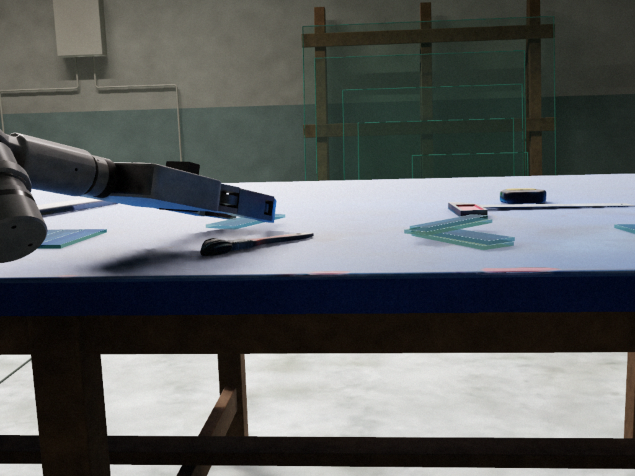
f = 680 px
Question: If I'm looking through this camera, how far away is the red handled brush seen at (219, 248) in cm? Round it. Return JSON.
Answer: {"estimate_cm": 82}

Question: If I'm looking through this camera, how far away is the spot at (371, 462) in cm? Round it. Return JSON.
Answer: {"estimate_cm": 142}

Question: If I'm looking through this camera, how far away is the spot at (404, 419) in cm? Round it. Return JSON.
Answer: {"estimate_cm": 216}

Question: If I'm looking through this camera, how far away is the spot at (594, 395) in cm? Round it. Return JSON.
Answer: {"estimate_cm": 231}

